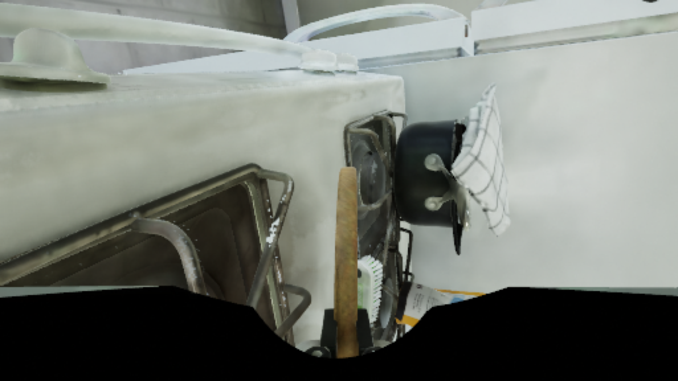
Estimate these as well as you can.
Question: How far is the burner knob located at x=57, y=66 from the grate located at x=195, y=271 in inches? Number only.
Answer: 5.0

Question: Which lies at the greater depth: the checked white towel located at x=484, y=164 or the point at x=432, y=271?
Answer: point at x=432, y=271

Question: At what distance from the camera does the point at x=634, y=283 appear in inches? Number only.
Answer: 24.7

